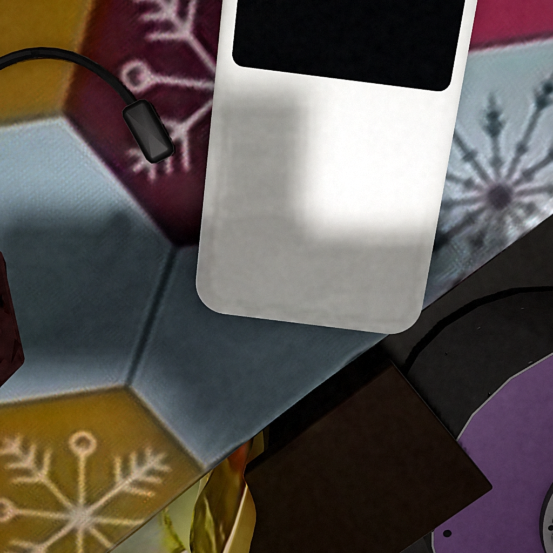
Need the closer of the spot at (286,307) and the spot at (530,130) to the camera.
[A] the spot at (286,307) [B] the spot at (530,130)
A

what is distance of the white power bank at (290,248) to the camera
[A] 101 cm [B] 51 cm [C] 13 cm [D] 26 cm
C

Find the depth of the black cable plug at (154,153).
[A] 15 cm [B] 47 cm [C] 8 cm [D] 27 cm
A

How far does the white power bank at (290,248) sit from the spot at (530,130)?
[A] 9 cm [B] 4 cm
A

